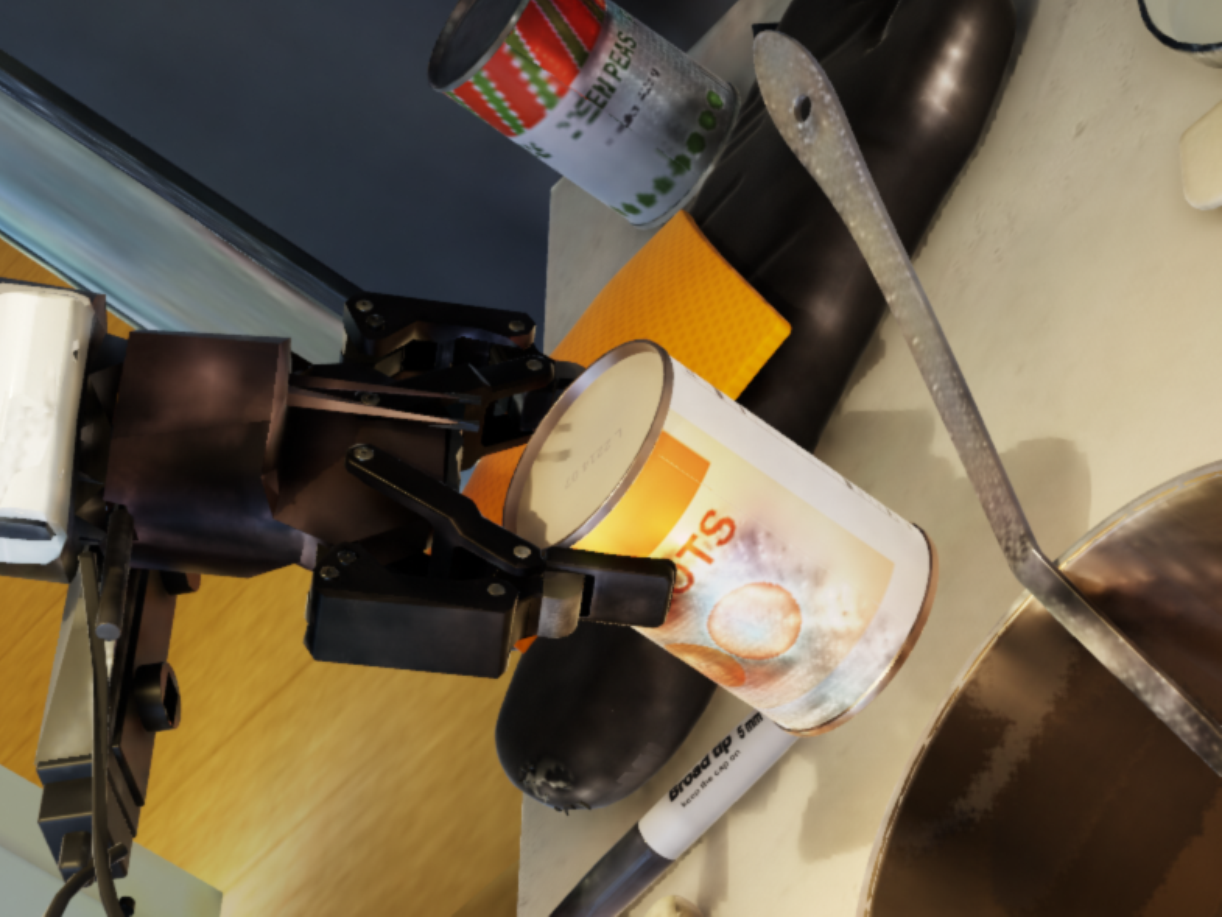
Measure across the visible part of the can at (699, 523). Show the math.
Physical size ≈ 13.2 cm
Edges: (545, 416), (902, 665)
Apparent size = √((902 − 545)² + (665 − 416)²) = 435 px
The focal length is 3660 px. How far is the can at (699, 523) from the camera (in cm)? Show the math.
Depth = focal length × physical size / apparent size = 3660 × 13.2 / 435 = 111.1 cm
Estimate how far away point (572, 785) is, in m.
1.300
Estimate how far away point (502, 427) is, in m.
1.129
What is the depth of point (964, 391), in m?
0.910
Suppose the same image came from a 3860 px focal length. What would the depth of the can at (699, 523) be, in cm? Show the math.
Depth = focal length × physical size / apparent size = 3860 × 13.2 / 435 = 117.1 cm
